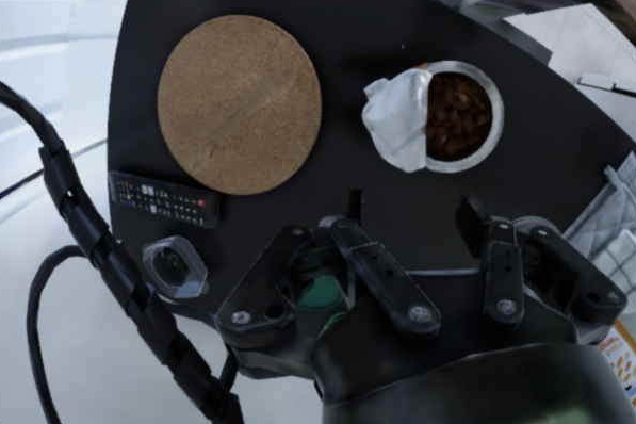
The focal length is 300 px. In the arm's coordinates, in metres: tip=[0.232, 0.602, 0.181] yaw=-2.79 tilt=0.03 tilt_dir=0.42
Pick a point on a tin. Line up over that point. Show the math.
Tin: at (406, 114)
Spot straight below the gripper: (394, 147)
Error right in the image ≈ 0.001 m
Error up in the image ≈ 0.044 m
Image right, in the arm's axes = (cos(yaw), sin(yaw)) = (cos(-2.79), sin(-2.79)) = (-0.939, -0.344)
Image up, in the arm's axes = (-sin(yaw), cos(yaw)) = (0.344, -0.939)
Move = error right · image right + error up · image up = 0.001 · (-0.939, -0.344) + 0.044 · (0.344, -0.939) = (0.014, -0.042) m
New position = tip + move = (0.232, 0.602) + (0.014, -0.042) = (0.246, 0.560) m
Length of the move = √(0.014² + (-0.042)²) = 0.044 m
Already lined up (within 0.02 m)? 0.044 ≥ 0.02, so no
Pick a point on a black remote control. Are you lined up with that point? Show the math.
Black remote control: at (163, 199)
Spot straight below the gripper: (394, 147)
Error right in the image ≈ -0.259 m
Error up in the image ≈ -0.055 m
Image right, in the arm's axes = (cos(yaw), sin(yaw)) = (cos(-2.79), sin(-2.79)) = (-0.939, -0.344)
Image up, in the arm's axes = (-sin(yaw), cos(yaw)) = (0.344, -0.939)
Move = error right · image right + error up · image up = -0.259 · (-0.939, -0.344) + (-0.055) · (0.344, -0.939) = (0.224, 0.141) m
New position = tip + move = (0.232, 0.602) + (0.224, 0.141) = (0.456, 0.743) m
Length of the move = √(0.224² + 0.141²) = 0.265 m
Lined up (within 0.02 m)? 0.265 ≥ 0.02, so no
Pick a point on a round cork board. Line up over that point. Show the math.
Round cork board: at (265, 120)
Spot straight below the gripper: (394, 147)
Error right in the image ≈ -0.121 m
Error up in the image ≈ 0.027 m
Image right, in the arm's axes = (cos(yaw), sin(yaw)) = (cos(-2.79), sin(-2.79)) = (-0.939, -0.344)
Image up, in the arm's axes = (-sin(yaw), cos(yaw)) = (0.344, -0.939)
Move = error right · image right + error up · image up = -0.121 · (-0.939, -0.344) + 0.027 · (0.344, -0.939) = (0.123, 0.016) m
New position = tip + move = (0.232, 0.602) + (0.123, 0.016) = (0.355, 0.618) m
Length of the move = √(0.123² + 0.016²) = 0.124 m
Already lined up (within 0.02 m)? 0.124 ≥ 0.02, so no
